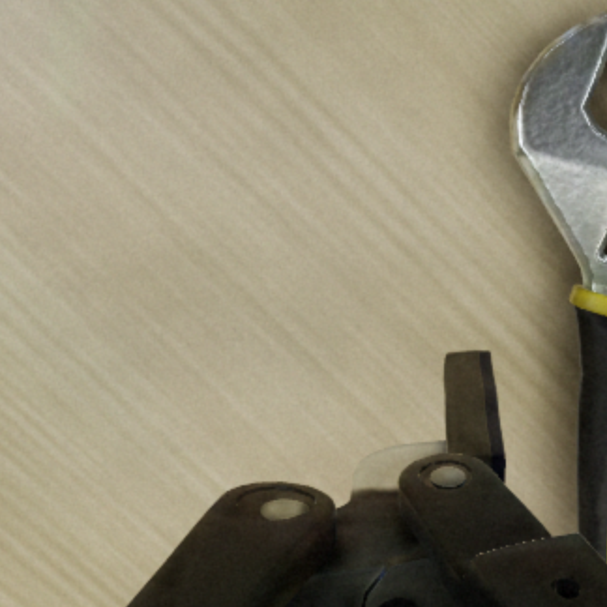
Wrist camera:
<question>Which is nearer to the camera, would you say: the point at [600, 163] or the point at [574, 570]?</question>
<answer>Going with the point at [574, 570].</answer>
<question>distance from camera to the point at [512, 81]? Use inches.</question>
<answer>Roughly 9.3 inches from the viewpoint.</answer>
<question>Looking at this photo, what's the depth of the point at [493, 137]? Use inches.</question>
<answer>Its depth is about 9.4 inches.</answer>
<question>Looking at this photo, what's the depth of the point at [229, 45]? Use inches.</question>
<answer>Somewhere near 9.5 inches.</answer>
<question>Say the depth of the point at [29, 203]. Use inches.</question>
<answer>About 9.9 inches.</answer>
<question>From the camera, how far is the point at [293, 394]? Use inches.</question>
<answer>Estimated at 9.9 inches.</answer>
